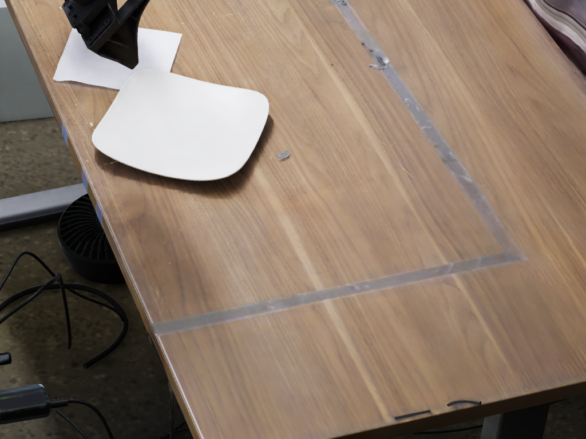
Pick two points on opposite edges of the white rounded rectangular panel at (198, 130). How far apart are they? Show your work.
Actual span ≈ 21.0 cm
Edges: (107, 111), (256, 143)
Span in the image = sqrt((256 - 107)^2 + (143 - 111)^2) = 152 px
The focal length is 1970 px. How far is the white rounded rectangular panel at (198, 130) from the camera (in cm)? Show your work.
Distance from the camera = focal length * actual span / span in the image = 1970 * 21.0 / 152 = 272.2 cm
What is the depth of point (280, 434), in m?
2.254
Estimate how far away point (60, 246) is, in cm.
369.2
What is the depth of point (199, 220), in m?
2.526
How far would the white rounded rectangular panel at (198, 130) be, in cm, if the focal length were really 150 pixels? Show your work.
Distance from the camera = focal length * actual span / span in the image = 150 * 21.0 / 152 = 20.7 cm
